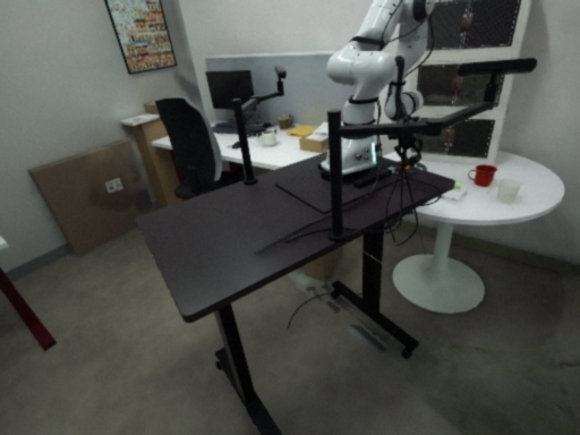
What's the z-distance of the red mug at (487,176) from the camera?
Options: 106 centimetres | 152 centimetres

152 centimetres

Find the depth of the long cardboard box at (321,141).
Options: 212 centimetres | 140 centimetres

212 centimetres

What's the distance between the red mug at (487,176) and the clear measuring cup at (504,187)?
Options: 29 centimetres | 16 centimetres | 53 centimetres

16 centimetres

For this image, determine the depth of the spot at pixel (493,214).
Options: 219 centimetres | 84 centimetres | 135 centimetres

135 centimetres

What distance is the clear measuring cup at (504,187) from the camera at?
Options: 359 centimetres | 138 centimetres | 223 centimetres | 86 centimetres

138 centimetres

